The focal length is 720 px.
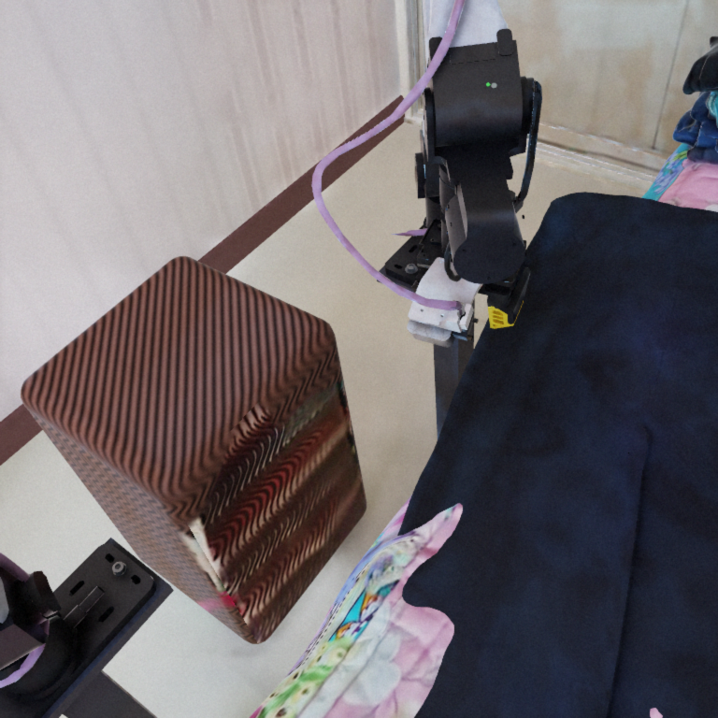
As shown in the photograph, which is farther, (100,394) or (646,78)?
(646,78)

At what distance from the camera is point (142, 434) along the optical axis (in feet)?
2.511

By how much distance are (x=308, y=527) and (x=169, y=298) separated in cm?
36.8

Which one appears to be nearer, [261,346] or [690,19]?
[261,346]

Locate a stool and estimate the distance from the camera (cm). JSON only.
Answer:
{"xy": [236, 451], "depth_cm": 77.7}

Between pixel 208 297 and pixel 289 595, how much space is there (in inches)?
17.94

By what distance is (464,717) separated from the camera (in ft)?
1.711

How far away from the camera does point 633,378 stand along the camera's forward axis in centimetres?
70.7

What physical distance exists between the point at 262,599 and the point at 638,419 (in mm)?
566

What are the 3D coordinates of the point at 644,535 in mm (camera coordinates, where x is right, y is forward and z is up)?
(239, 601, -148)

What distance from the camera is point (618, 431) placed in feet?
2.183

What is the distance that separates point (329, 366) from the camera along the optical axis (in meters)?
0.871

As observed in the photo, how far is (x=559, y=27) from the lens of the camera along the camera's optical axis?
5.224 feet

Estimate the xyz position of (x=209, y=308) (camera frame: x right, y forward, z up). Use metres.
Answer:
(-0.183, 0.883, 0.063)

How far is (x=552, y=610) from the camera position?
1.860 ft

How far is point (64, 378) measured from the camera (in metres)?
0.831

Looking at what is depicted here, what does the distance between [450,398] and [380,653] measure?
56.5cm

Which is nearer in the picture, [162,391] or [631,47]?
[162,391]
